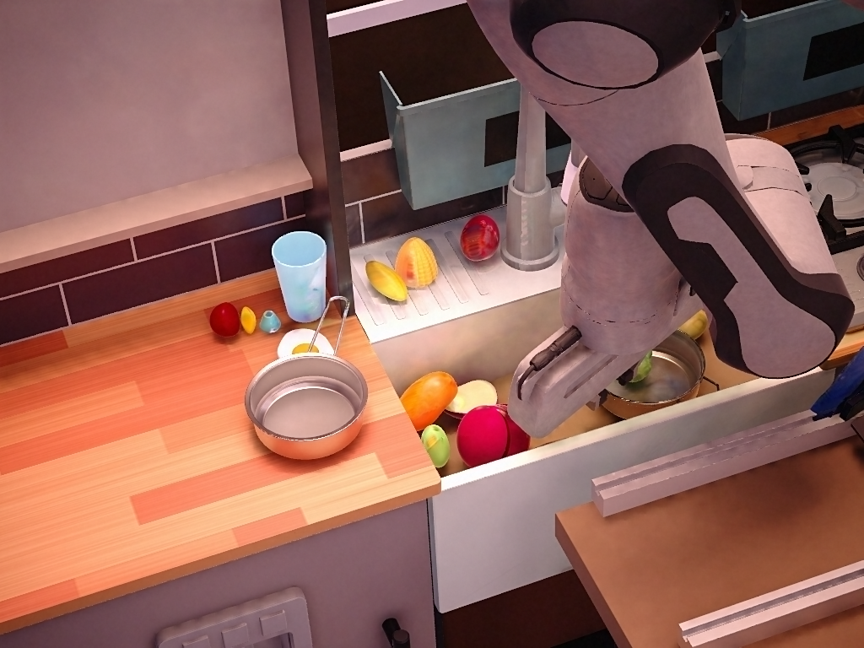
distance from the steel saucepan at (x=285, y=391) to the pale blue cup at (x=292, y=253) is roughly 0.12 m
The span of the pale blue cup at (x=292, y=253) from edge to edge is 0.04 m.
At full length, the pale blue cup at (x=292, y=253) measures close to 0.07 m.
